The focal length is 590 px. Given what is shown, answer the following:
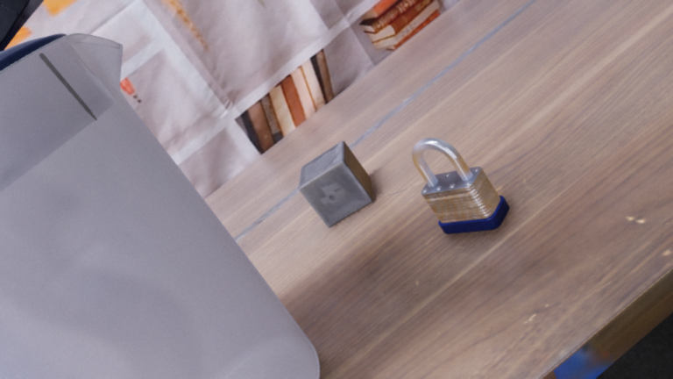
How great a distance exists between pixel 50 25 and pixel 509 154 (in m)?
0.692

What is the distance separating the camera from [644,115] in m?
0.415

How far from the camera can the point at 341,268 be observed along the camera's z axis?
0.504 metres

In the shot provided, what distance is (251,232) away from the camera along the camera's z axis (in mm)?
709

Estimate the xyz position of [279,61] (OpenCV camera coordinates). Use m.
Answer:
(-0.094, -0.210, 0.962)

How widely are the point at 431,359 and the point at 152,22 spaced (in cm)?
72.4

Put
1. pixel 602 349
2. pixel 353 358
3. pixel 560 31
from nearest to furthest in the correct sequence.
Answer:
1. pixel 602 349
2. pixel 353 358
3. pixel 560 31

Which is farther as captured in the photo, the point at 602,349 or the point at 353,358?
the point at 353,358

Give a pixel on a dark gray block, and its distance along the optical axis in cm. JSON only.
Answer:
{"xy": [319, 179], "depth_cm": 55.8}

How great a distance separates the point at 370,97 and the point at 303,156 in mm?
135

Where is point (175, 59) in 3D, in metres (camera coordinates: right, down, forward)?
(-0.249, -0.202, 0.906)

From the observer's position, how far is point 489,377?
311mm

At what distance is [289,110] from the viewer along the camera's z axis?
98.7 cm

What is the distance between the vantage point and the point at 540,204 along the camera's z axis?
0.405m

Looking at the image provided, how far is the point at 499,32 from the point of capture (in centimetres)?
74.9

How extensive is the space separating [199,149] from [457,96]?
463 mm

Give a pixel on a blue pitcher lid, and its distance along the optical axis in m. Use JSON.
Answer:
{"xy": [6, 60], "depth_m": 0.271}

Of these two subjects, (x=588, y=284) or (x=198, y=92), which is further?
(x=198, y=92)

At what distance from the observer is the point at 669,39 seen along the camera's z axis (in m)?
0.479
